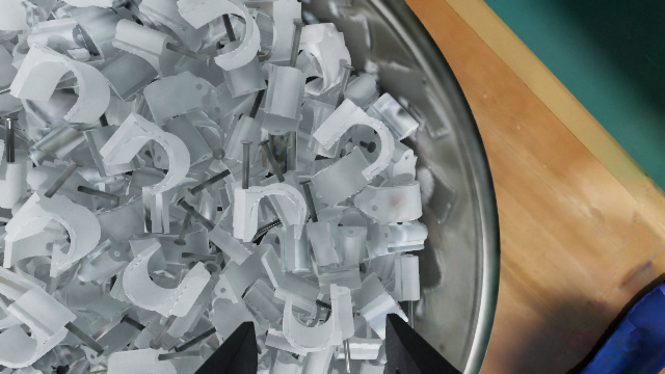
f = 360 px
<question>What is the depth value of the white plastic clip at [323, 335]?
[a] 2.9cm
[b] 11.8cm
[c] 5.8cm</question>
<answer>[b]</answer>
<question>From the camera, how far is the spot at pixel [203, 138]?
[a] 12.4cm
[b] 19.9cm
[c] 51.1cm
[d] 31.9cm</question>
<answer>[a]</answer>
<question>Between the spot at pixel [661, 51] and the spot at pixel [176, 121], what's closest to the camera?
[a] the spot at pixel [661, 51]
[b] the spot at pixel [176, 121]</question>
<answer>[b]</answer>
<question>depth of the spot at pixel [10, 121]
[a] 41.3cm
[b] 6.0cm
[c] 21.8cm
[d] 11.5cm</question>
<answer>[d]</answer>
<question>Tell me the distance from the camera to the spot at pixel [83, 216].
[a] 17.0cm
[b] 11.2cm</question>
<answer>[b]</answer>
